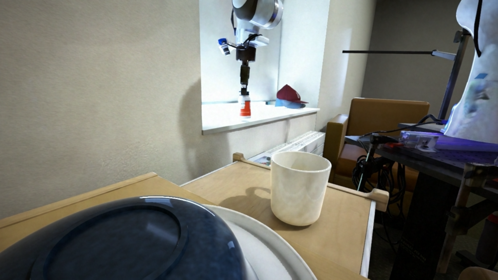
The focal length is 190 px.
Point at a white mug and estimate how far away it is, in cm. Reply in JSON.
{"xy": [288, 182], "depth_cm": 27.4}
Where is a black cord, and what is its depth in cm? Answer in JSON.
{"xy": [432, 122], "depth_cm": 64.6}
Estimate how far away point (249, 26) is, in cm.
68.4
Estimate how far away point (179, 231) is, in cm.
12.7
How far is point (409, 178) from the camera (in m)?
1.233
